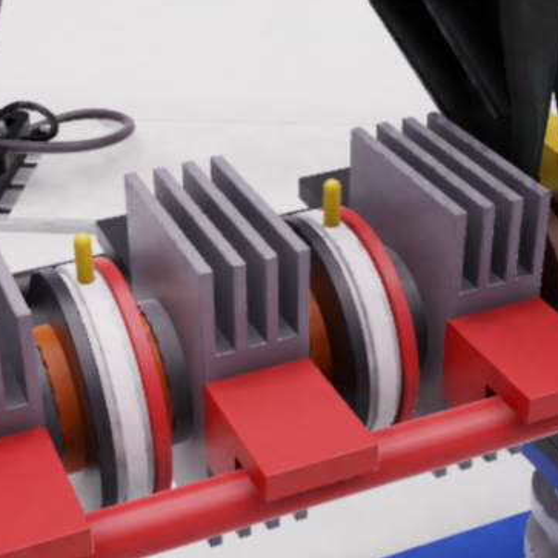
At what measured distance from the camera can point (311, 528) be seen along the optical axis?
49.1 cm

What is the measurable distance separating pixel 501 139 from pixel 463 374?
0.065 metres

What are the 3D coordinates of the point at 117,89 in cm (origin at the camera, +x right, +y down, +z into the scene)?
(-11.2, -13.1, 84.9)

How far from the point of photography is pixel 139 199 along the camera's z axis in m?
0.293

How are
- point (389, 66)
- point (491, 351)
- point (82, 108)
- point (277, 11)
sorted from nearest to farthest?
point (491, 351) < point (82, 108) < point (389, 66) < point (277, 11)

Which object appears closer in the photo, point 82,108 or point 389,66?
point 82,108

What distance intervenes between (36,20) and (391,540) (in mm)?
623

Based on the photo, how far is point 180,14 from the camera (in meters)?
0.981

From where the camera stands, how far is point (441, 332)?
0.302m

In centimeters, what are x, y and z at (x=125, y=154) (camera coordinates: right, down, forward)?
(-9.5, -7.7, 76.1)

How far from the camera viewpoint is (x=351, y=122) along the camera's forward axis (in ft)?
2.621

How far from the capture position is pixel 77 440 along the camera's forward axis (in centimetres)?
27.9

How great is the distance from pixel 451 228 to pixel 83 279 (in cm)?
8.5

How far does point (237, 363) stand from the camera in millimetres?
278

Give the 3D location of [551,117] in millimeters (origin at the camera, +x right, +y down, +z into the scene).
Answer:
(85, -51, 392)

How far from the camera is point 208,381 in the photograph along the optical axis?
27.7 centimetres

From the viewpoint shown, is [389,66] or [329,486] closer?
[329,486]

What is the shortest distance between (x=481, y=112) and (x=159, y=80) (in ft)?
1.837

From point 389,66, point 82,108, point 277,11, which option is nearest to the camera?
point 82,108

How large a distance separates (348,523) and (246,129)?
1.170 ft

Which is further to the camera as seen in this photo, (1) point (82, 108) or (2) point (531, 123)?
(1) point (82, 108)

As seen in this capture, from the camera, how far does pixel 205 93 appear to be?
2.766 ft

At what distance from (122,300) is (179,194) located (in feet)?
0.104
